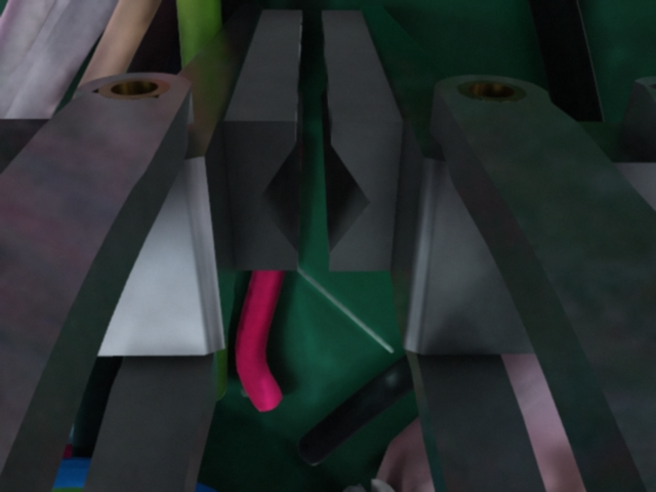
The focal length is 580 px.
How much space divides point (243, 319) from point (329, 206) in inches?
2.44

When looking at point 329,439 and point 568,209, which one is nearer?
point 568,209

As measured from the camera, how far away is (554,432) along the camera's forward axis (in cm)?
11.0

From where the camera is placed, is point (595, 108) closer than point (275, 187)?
No

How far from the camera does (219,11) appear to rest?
96mm

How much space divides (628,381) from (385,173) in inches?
1.77

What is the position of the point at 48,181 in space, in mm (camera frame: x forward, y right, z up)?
(35, -17, 4)

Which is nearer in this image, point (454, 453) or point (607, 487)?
point (607, 487)

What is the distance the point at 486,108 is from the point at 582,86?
68mm

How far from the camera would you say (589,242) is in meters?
0.030

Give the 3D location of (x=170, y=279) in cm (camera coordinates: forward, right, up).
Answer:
(5.5, -1.5, -0.3)

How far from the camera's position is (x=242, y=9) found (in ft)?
0.353

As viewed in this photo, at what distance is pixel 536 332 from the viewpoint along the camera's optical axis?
0.093 ft

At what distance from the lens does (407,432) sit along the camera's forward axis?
13.2cm

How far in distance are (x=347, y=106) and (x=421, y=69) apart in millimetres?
16

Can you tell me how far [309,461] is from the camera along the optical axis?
0.457 feet

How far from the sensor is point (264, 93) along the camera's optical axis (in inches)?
2.71
